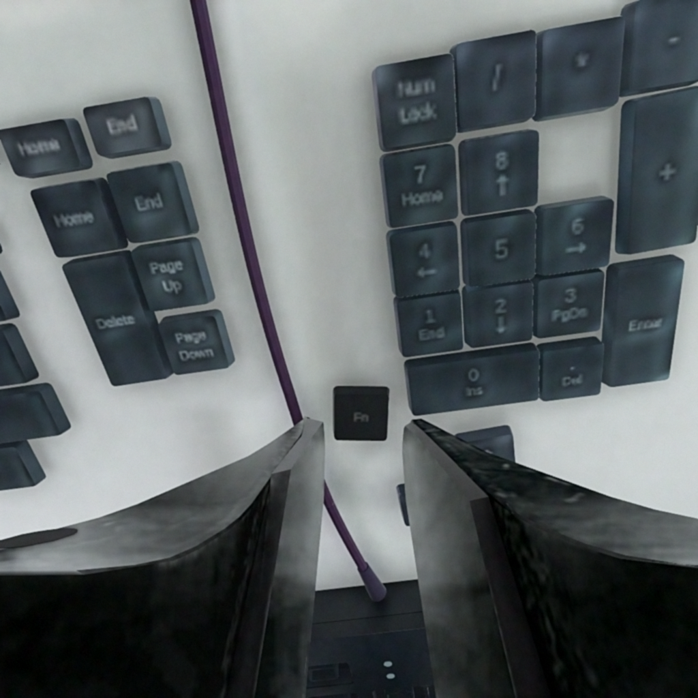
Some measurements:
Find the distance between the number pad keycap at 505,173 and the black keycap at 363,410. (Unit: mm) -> 66
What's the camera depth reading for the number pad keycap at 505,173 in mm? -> 93
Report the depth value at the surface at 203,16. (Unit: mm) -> 85
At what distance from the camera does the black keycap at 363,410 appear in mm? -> 115
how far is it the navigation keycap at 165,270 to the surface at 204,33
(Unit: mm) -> 50
